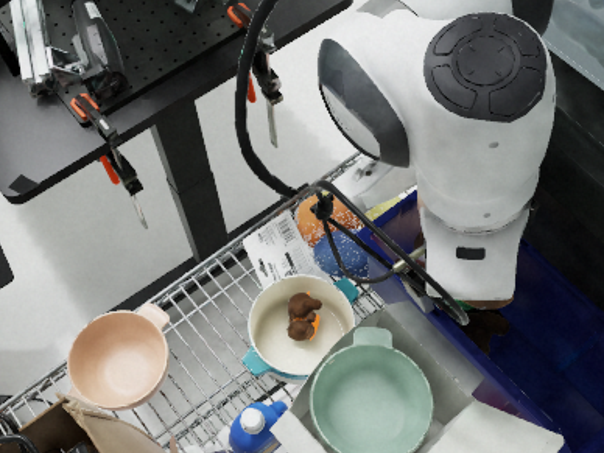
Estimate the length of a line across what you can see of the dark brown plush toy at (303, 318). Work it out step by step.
Actual span: about 5.8 cm
Edges: (303, 340), (305, 292)
Span in pixels = sqrt((305 - 303)^2 + (340 - 292)^2) = 48 px
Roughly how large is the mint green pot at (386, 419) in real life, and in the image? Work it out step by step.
Actual span: about 12.1 cm
Edges: (325, 359), (415, 449)
Span in pixels = sqrt((415 - 325)^2 + (449 - 359)^2) = 127 px
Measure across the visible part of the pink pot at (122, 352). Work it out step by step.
Actual span: about 12.3 cm
Edges: (67, 357), (169, 357)
Span in pixels = 169 - 67 = 102 px
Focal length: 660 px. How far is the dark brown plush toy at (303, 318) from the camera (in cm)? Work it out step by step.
Distance = focal length * actual span / span in pixels = 660 * 5.8 / 48 = 79.8 cm
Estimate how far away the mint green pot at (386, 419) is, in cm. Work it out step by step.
Distance = focal length * actual span / span in pixels = 660 * 12.1 / 127 = 62.9 cm
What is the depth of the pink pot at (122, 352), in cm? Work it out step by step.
Distance = focal length * actual span / span in pixels = 660 * 12.3 / 102 = 79.6 cm
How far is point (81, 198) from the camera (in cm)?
180.2
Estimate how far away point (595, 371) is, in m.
0.708
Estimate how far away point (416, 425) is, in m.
0.650
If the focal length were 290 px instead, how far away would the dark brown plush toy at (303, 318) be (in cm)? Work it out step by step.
Distance = focal length * actual span / span in pixels = 290 * 5.8 / 48 = 35.0 cm
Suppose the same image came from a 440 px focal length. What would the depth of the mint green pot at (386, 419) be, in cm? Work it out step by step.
Distance = focal length * actual span / span in pixels = 440 * 12.1 / 127 = 41.9 cm
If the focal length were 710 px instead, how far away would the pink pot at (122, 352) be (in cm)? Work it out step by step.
Distance = focal length * actual span / span in pixels = 710 * 12.3 / 102 = 85.6 cm
